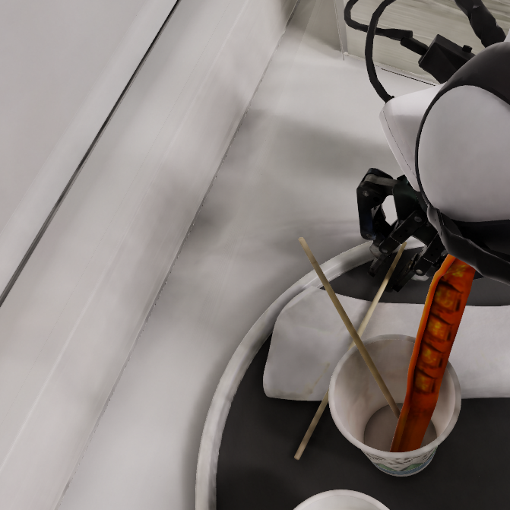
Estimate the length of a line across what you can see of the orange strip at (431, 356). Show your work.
Actual size ≈ 2.4 cm
Opposite edges: (412, 351), (447, 361)
Size in pixels = √((447 − 412)² + (361 − 351)²) = 36 px
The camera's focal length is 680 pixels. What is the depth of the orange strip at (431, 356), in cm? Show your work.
Depth = focal length × actual size ÷ size in pixels = 680 × 2.4 ÷ 36 = 45.3 cm
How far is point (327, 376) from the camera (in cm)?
59.5
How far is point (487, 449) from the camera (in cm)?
54.1
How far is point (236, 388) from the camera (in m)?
0.609
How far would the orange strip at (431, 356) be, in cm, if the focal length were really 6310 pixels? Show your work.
Depth = focal length × actual size ÷ size in pixels = 6310 × 2.4 ÷ 36 = 420.7 cm
